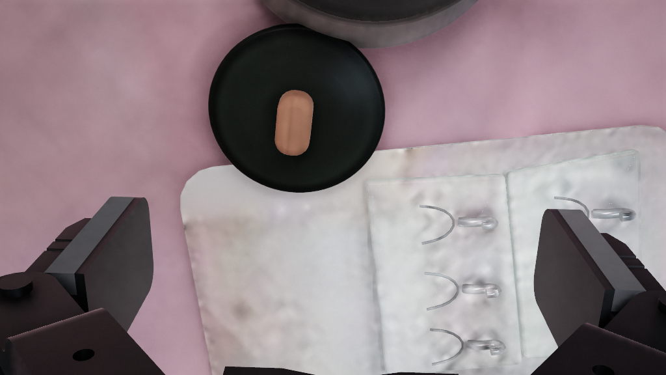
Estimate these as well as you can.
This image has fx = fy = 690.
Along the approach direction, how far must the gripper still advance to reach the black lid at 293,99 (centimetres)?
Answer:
7.0 centimetres
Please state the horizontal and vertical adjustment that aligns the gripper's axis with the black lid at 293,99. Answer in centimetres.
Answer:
left: 1.7 centimetres, then up: 1.4 centimetres
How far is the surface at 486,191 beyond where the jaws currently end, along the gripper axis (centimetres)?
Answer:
9.0 centimetres
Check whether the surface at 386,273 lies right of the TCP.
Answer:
yes
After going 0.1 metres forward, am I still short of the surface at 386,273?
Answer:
no
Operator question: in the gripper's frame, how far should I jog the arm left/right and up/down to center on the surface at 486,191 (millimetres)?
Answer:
right: 50 millimetres, then down: 25 millimetres
